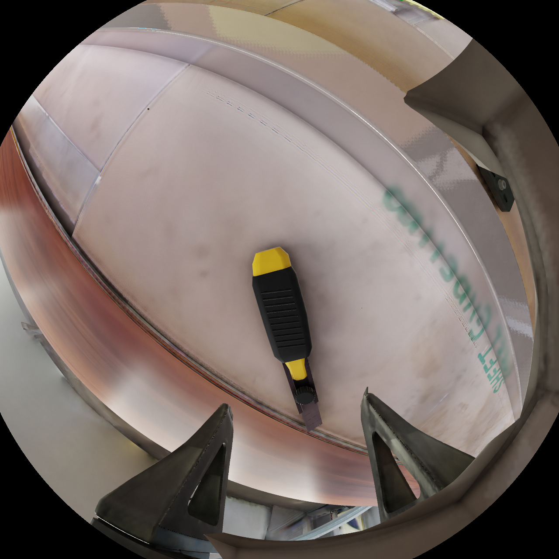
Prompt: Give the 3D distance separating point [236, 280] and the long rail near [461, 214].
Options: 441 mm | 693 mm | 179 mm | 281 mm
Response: 179 mm

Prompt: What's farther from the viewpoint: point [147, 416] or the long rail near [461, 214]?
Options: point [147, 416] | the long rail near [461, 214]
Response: point [147, 416]

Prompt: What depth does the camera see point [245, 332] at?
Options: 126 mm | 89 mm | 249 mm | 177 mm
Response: 177 mm

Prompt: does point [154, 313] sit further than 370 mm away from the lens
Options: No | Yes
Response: No

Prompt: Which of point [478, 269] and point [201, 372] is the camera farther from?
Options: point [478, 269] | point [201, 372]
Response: point [201, 372]

